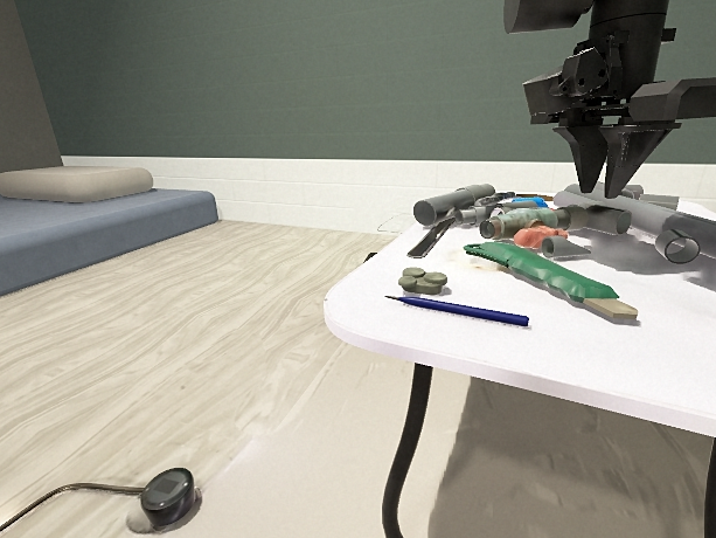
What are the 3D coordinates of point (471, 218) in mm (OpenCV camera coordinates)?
(156, -71, 502)

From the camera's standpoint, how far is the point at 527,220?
0.423m

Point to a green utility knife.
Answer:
(535,267)

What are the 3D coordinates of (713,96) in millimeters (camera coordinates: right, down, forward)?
(259, -126, 261)

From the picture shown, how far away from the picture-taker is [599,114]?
35.9 centimetres

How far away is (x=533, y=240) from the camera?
1.303ft

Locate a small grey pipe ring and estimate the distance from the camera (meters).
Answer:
(680, 257), 0.370 meters

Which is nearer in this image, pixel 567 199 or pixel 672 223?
pixel 672 223

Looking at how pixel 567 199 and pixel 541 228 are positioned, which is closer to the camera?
pixel 541 228

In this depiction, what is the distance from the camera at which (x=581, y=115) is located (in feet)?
1.224

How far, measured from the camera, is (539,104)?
33.6 centimetres

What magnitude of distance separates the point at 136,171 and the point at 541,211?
1.735m

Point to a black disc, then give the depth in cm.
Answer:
(178, 494), 41.9 cm

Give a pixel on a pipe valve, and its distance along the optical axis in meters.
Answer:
(515, 223), 0.421 meters

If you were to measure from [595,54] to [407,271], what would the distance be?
233 mm

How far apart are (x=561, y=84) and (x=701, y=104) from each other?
0.317 feet

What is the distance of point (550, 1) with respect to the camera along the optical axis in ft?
0.994

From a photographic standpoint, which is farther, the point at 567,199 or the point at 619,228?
the point at 567,199

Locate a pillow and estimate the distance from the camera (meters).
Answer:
(80, 187), 1.421 meters

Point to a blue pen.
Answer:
(454,308)

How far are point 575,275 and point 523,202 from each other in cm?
23.8

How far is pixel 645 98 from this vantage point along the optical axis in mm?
280

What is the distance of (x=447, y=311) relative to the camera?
0.279 meters
